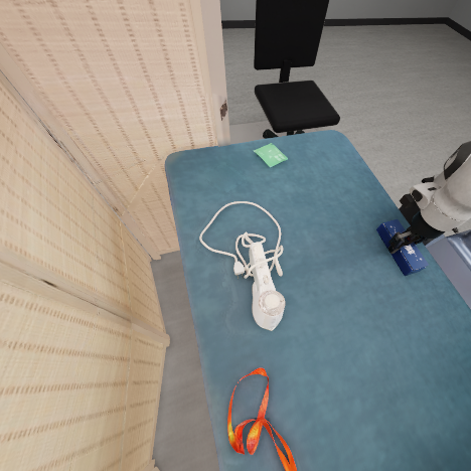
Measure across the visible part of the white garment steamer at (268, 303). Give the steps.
Real size ≈ 14.8 cm
Edge pixels: (268, 266), (268, 330)
Apparent size = 330 - 266 = 64 px
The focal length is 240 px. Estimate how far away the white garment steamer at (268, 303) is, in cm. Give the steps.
Depth = focal length × real size / apparent size = 240 × 14.8 / 64 = 55.5 cm
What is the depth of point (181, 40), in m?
0.609
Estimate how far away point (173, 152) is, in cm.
86.2
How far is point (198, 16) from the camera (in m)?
0.576
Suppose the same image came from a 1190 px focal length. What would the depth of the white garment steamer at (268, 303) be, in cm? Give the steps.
Depth = focal length × real size / apparent size = 1190 × 14.8 / 64 = 275.2 cm
